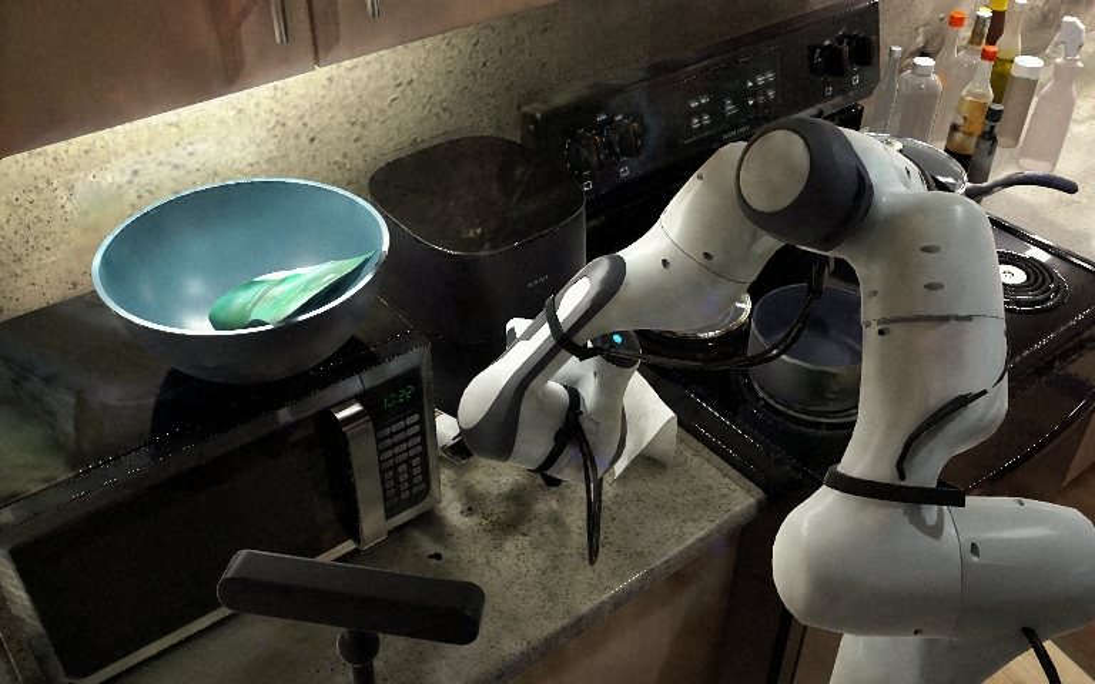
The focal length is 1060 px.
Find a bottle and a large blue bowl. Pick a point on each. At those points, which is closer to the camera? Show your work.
Bottle: at (876, 126), depth ≈ 201.3 cm
Large blue bowl: at (267, 231), depth ≈ 122.2 cm
Depths: 122.2 < 201.3
Answer: large blue bowl
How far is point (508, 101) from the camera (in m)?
1.566
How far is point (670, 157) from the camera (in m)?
1.648
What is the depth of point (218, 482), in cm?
107.4
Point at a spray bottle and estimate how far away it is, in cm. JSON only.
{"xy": [1061, 90], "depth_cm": 196.2}
